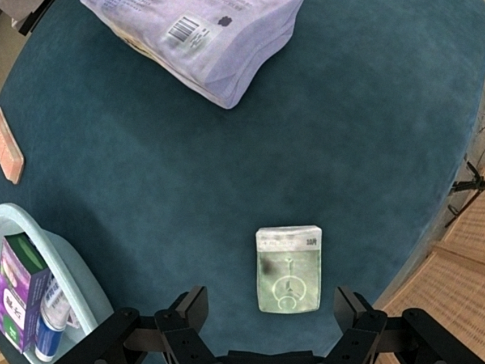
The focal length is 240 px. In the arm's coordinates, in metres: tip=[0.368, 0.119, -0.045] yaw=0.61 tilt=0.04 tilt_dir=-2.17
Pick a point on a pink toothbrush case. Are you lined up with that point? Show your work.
Pink toothbrush case: pixel (10, 151)
Going straight down, the gripper lands at: (273, 274)
Offset right in the picture ~ -0.403 m
Offset up in the picture ~ 0.100 m
Picture right, in the arm's axes = (cos(yaw), sin(yaw)) = (cos(0.61), sin(0.61)) = (0.820, 0.573)
Picture up, in the arm's axes = (-sin(yaw), cos(yaw)) = (-0.573, 0.820)
Move = offset right * picture right + offset up * picture up = -0.403 * (0.820, 0.573) + 0.100 * (-0.573, 0.820) = (-0.388, -0.149) m
Target = tip + move = (0.368, 0.119) + (-0.388, -0.149) = (-0.020, -0.030) m
Distance to move = sqrt((-0.388)**2 + (-0.149)**2) = 0.416 m
Lined up (within 0.02 m)? 0.416 >= 0.02, so no
